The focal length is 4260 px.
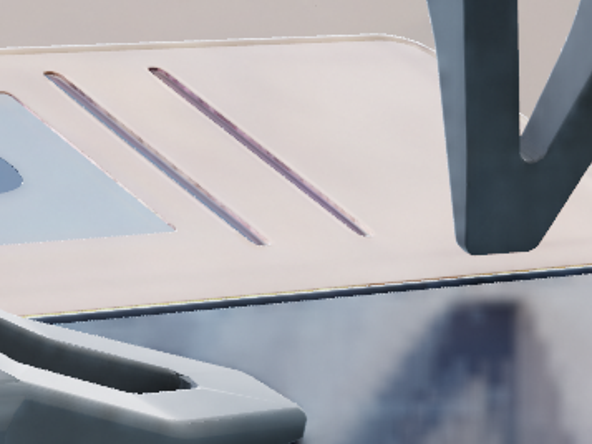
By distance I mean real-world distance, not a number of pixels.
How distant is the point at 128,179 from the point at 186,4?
39.5 cm

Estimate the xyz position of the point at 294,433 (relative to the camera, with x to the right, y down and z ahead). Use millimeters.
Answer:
(0, 26, 529)

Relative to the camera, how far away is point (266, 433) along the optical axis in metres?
0.522

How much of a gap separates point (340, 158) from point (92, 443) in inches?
7.38

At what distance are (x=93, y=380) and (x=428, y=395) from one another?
2.09 inches

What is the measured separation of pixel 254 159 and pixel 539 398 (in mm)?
103

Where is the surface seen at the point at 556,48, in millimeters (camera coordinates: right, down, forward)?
(62, -41, 1016)

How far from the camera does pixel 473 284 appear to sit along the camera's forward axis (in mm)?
606

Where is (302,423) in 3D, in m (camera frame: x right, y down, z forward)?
(0.001, 0.025, 0.531)

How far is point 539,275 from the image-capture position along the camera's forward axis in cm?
61.5

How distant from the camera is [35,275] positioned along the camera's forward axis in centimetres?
59.4

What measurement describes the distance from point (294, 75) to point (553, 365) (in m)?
0.125

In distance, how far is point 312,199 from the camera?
2.122 ft

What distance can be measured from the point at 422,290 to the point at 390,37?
126mm

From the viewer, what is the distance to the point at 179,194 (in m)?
0.634

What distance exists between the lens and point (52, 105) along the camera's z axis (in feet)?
2.134

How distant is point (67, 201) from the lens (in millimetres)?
621

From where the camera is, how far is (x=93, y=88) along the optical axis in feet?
2.169

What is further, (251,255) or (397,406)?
(251,255)
